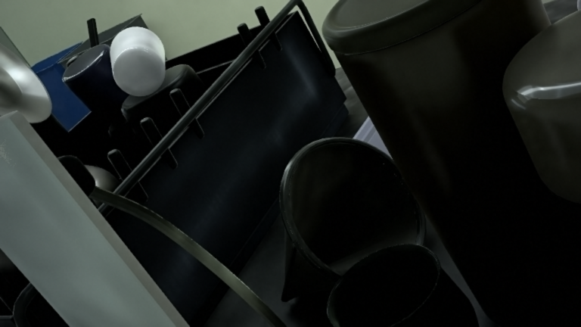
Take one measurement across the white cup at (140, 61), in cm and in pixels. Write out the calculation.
Actual size ≈ 5.3 cm
Endpoints: (110, 61), (164, 61)
Size in the image = 164 - 110 = 54 px
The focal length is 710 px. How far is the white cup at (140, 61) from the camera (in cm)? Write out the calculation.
Depth = focal length × actual size / size in the image = 710 × 5.3 / 54 = 69.7 cm
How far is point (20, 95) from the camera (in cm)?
77.4
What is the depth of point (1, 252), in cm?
55.1
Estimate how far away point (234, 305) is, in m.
0.58
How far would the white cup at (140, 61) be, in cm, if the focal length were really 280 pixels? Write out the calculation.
Depth = focal length × actual size / size in the image = 280 × 5.3 / 54 = 27.5 cm
